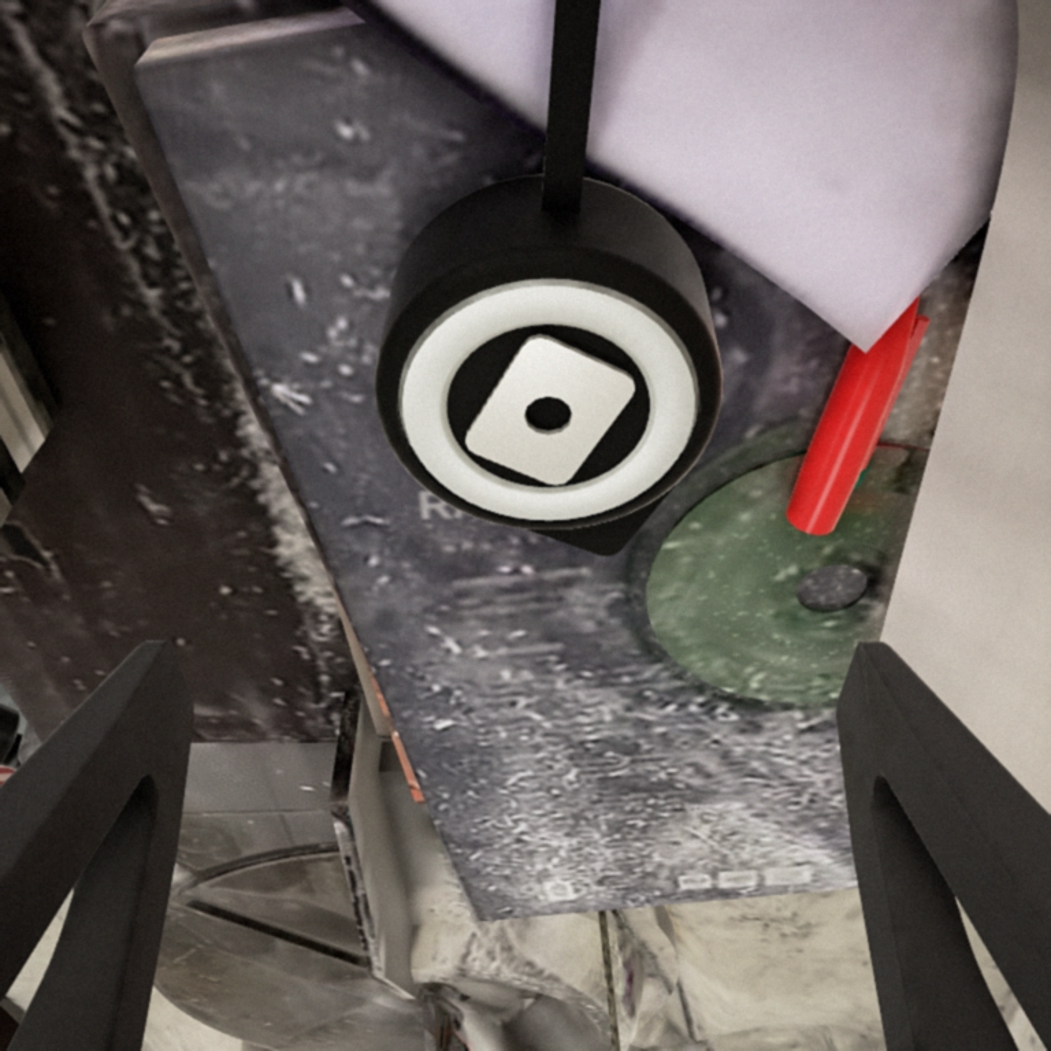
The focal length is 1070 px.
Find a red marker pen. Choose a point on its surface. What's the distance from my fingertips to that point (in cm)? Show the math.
Where the fingertips would meet: pixel (515, 671), depth ≈ 12.9 cm
Red marker pen: pixel (869, 394), depth ≈ 19.7 cm
Forward = object depth - fingertip depth = 19.7 - 12.9 = 6.8 cm
Right of the fingertips ≈ 6.5 cm
Down from the fingertips ≈ -4.2 cm
Straight-line distance = sqrt(forward^2 + right^2 + down^2) = sqrt(6.8^2 + 6.5^2 + (-4.2)^2) = 10.3 cm
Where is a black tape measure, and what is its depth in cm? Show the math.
Pixel: (534, 401)
Edge pixels: (447, 206), (722, 371)
Size in pixels = sqrt((722 - 447)^2 + (371 - 206)^2) = 321 px
Actual size ≈ 5.2 cm
Depth = focal length * actual size / size in pixels = 1070 * 5.2 / 321 = 17.3 cm
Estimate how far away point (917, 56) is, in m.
0.160
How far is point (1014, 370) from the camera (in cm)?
17.4
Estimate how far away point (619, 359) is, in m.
0.170
